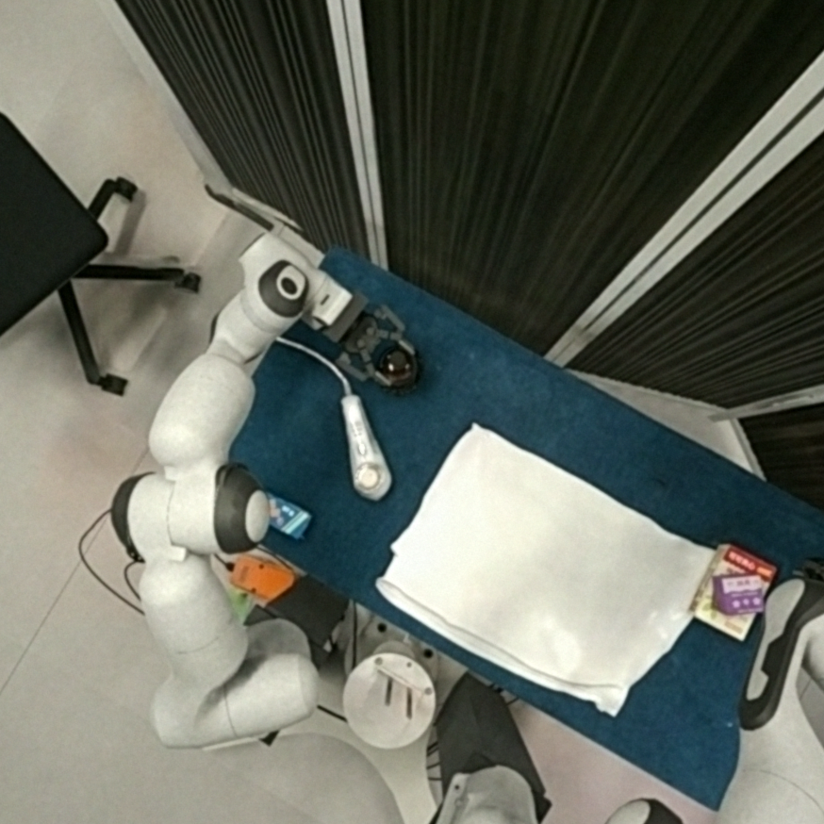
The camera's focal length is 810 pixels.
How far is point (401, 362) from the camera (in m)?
1.394
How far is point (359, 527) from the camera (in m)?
1.589
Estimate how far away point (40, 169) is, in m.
1.895
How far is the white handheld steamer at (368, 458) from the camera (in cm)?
158.9
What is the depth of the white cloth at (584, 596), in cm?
154.9
